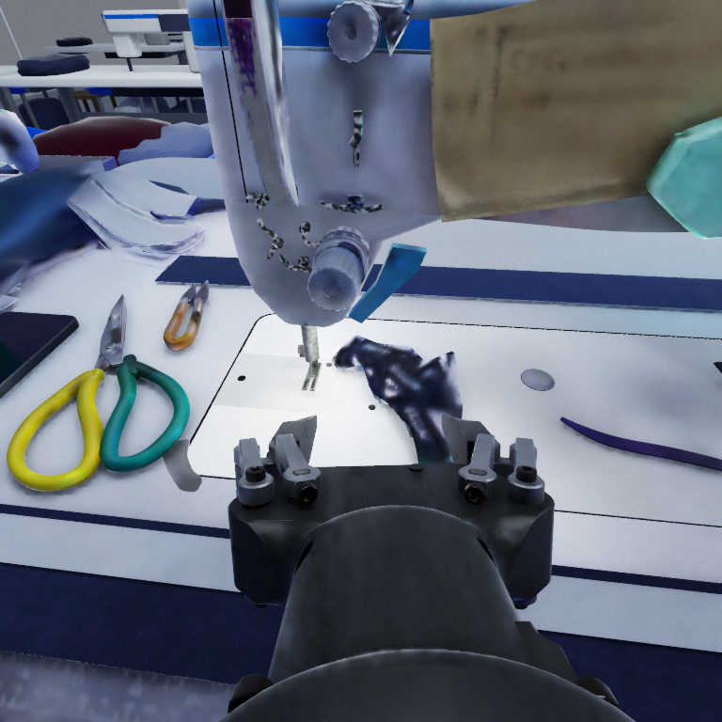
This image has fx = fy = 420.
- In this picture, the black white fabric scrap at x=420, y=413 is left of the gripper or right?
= right
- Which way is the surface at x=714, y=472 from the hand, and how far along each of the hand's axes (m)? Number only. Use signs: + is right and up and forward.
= [0.197, -0.034, 0.007]
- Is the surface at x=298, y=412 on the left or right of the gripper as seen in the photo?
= left
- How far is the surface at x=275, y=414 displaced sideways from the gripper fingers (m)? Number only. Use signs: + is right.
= -0.069
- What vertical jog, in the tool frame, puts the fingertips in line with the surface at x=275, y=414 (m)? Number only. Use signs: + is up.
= -0.012
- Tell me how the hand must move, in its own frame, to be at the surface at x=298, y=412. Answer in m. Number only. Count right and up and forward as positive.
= [-0.054, -0.011, 0.048]
